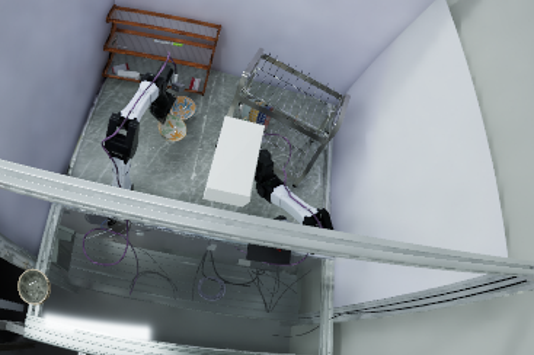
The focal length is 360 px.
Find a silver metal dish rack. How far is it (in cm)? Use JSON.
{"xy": [288, 69], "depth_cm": 135.9}
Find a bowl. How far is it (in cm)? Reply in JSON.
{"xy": [37, 285], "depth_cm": 93.5}
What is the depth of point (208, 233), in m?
0.431
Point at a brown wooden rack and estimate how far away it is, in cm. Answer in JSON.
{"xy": [186, 60], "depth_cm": 141.0}
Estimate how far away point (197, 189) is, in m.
1.387
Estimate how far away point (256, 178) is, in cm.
122.6
